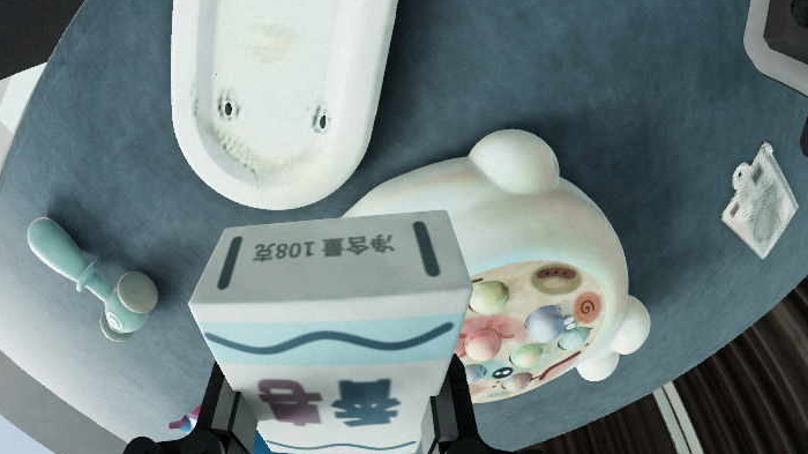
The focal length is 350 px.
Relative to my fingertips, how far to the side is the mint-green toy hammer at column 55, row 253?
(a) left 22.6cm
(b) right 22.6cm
a
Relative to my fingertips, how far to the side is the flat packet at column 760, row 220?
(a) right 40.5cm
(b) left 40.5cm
a
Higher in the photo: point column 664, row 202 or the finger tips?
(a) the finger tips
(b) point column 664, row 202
b
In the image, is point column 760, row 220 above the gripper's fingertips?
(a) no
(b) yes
b
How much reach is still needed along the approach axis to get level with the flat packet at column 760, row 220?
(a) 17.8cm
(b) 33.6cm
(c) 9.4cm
c
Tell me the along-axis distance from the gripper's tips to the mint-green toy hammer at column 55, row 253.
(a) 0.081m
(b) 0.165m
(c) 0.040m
a
